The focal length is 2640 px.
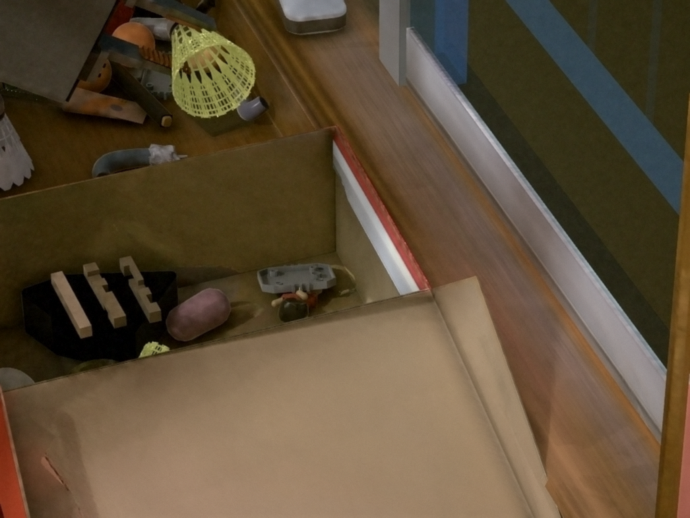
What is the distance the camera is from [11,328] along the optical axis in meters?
1.964

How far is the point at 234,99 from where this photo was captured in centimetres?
185.8

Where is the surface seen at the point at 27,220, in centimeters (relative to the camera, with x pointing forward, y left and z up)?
(191.8, 23.1, 2.8)

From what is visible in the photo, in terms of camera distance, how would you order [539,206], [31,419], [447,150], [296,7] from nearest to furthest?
[31,419], [539,206], [447,150], [296,7]

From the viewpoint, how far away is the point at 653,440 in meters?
1.712

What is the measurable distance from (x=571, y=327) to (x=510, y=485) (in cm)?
14.6

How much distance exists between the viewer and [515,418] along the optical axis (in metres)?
1.719

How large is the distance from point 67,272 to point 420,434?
1.163 ft

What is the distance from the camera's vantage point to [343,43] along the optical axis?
6.971 ft

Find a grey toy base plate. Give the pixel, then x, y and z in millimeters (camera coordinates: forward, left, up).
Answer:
(266, 276), at (2009, 60, -13)

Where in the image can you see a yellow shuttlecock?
(186,36)

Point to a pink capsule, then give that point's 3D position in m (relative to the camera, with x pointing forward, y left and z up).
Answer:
(202, 307), at (1.942, 0.105, -0.035)

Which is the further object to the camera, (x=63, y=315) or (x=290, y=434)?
(x=63, y=315)

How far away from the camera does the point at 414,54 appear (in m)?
2.036

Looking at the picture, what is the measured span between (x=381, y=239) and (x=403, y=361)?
0.145 m

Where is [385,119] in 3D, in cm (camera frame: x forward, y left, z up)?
(203.2, -3.1, 10.8)

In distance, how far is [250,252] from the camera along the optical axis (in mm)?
2012

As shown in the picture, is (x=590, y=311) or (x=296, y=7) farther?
(x=296, y=7)

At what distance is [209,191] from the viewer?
77.39 inches

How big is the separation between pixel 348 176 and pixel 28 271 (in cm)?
24.6

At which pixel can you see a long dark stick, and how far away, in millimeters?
[143,96], 2206 millimeters

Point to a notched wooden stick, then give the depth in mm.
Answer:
[114, 315], 1898 mm
